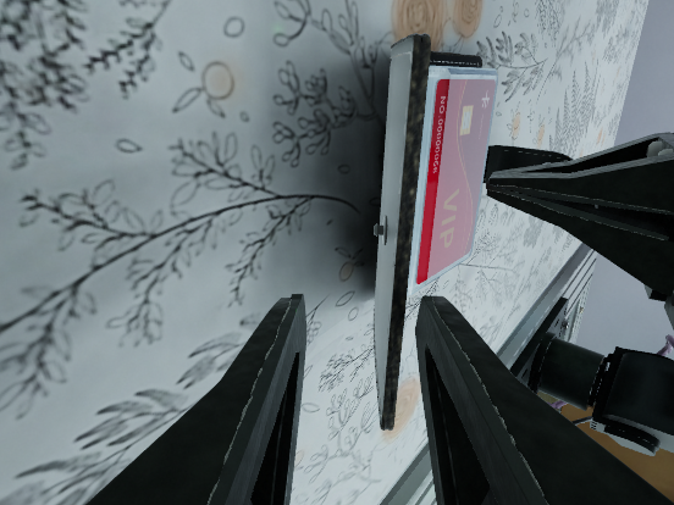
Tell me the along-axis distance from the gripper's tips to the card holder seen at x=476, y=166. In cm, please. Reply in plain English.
Only counting the approach direction, the card holder seen at x=476, y=166 is forward of the fingertip plane by 10.9 cm.
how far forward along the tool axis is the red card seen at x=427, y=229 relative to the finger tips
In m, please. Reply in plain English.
Ignoring sideways offset, the red card seen at x=427, y=229 is ahead of the fingertips along the gripper's pointing direction by 0.074 m.
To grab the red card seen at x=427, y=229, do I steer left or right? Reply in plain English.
Relative to the gripper, the red card seen at x=427, y=229 is on the right.
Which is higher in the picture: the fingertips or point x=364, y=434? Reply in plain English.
The fingertips are higher in the picture.
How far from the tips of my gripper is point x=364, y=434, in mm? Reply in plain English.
Point x=364, y=434 lies roughly 147 mm from the fingertips.
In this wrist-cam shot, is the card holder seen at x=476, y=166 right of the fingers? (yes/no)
Yes
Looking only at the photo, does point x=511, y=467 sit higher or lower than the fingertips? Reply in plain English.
In the photo, point x=511, y=467 appears lower than the fingertips.
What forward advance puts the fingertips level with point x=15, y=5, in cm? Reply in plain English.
Moving straight along its axis, the tool tip reaches the level of point x=15, y=5 after 1.3 cm.
